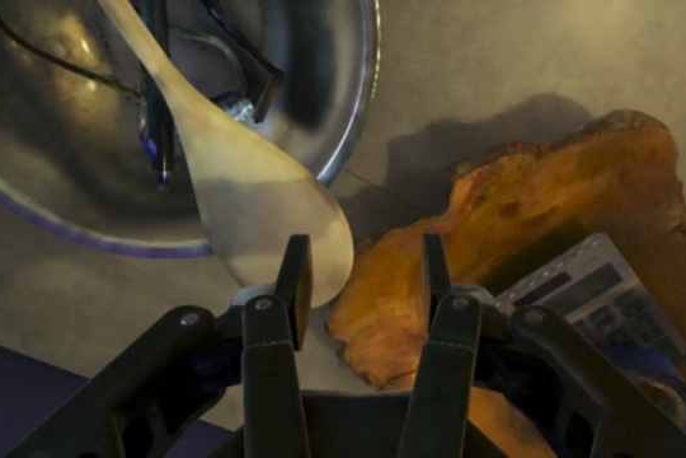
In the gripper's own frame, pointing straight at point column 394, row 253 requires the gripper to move down.
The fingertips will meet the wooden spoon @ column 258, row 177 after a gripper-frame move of 4.9cm to the left, 0.8cm up and 5.7cm forward.
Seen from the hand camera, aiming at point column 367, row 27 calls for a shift up.
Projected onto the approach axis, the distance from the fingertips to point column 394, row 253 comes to 9.8cm.
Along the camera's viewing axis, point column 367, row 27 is 21.3cm out.
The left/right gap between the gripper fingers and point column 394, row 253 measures 1.3cm to the right.
